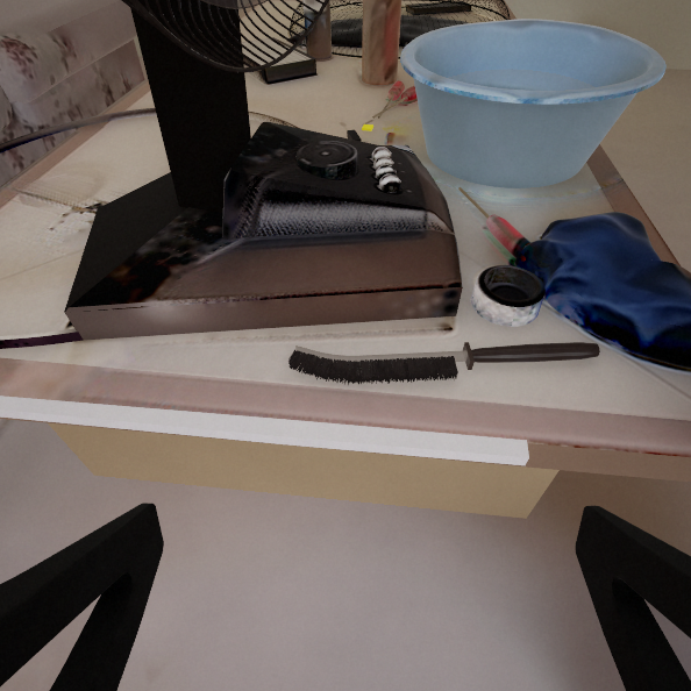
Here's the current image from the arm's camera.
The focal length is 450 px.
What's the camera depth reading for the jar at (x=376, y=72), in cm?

It's roughly 75 cm from the lens.

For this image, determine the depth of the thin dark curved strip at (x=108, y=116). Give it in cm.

Close to 66 cm.

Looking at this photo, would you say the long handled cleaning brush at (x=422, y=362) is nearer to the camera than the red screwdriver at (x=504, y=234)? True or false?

True.

